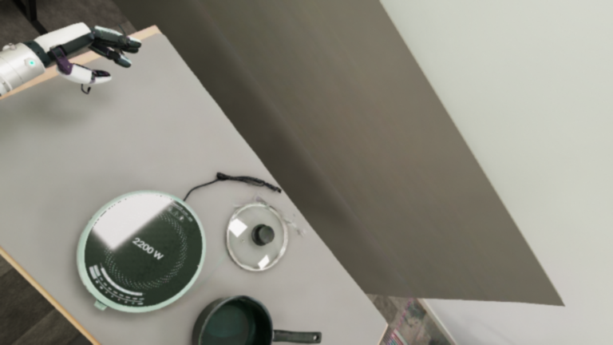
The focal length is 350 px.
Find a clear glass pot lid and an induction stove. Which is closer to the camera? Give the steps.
Clear glass pot lid: pixel (257, 235), depth ~ 96.2 cm
Induction stove: pixel (125, 260), depth ~ 73.2 cm
Compare the depths: 73.2 < 96.2
Answer: induction stove
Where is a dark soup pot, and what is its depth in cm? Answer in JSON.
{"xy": [214, 327], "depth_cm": 88.0}
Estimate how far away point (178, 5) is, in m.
1.405
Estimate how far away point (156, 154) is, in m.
0.887
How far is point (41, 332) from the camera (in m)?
1.274
